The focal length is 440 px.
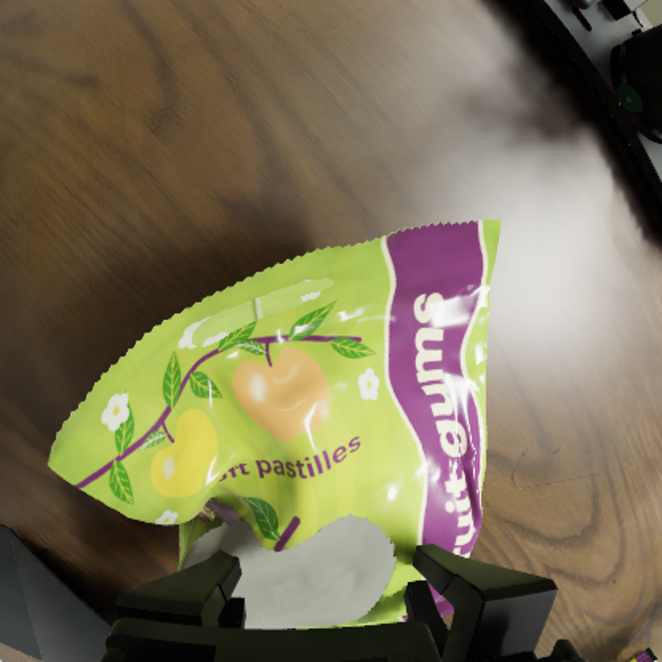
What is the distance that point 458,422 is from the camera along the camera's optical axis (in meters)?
0.144

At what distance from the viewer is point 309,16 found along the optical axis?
0.186 metres

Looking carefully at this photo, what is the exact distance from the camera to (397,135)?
8.06 inches

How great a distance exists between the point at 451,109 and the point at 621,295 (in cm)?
15.6

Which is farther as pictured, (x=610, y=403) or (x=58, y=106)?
(x=610, y=403)

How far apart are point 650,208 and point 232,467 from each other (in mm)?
285

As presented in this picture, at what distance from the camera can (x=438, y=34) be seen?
7.57 inches

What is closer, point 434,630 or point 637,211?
point 434,630

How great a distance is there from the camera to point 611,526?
28.5 cm

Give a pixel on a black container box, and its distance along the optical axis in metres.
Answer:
[53, 622], 0.243 metres

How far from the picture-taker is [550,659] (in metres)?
0.067

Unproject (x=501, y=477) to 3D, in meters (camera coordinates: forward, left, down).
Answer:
(0.259, -0.111, 0.095)

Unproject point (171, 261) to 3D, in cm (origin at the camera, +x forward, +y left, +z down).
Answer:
(21.1, 8.1, -3.6)

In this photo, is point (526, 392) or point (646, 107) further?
point (526, 392)

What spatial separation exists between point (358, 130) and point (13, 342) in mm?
231

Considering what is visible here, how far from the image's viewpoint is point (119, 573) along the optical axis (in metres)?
0.257

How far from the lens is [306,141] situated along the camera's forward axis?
0.202m
